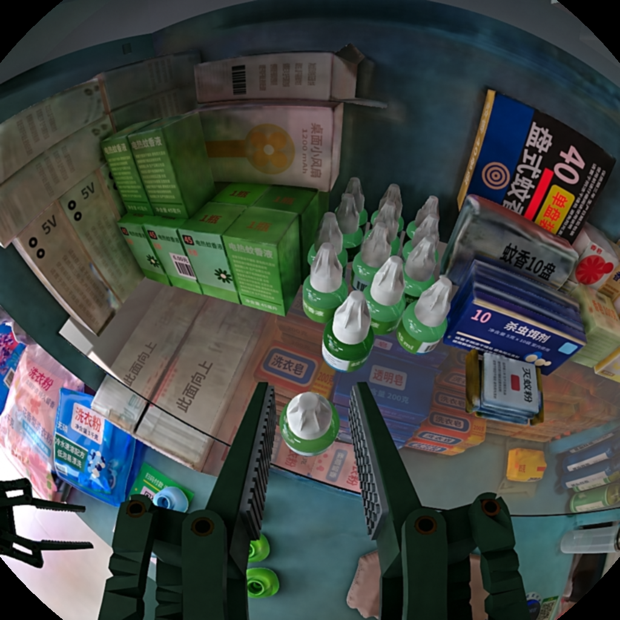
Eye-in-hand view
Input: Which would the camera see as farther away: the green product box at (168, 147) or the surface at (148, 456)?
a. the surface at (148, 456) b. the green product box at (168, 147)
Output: a
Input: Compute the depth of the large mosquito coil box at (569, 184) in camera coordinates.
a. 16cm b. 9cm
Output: a
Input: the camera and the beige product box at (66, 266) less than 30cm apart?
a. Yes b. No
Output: a
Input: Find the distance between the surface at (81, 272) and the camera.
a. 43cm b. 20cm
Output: b
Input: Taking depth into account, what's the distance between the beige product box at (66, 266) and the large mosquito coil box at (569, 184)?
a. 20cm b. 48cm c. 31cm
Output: b
